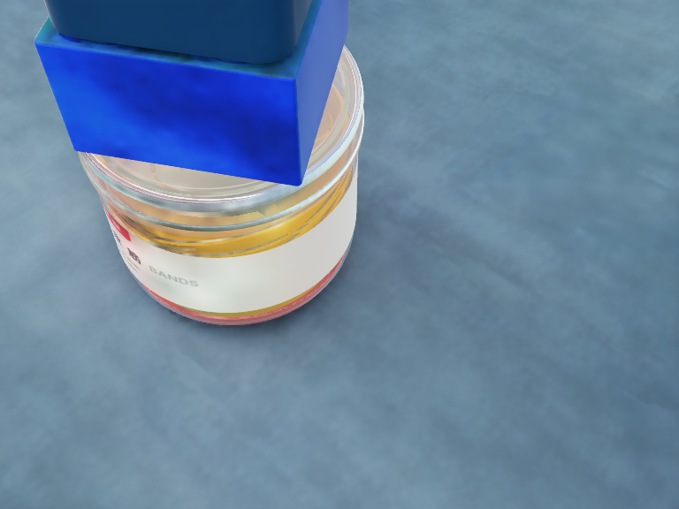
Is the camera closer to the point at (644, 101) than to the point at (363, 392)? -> no
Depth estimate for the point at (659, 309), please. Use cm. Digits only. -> 27.7
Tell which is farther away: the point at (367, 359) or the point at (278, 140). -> point at (367, 359)
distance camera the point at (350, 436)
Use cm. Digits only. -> 25.2
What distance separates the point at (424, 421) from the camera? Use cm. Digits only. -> 25.4
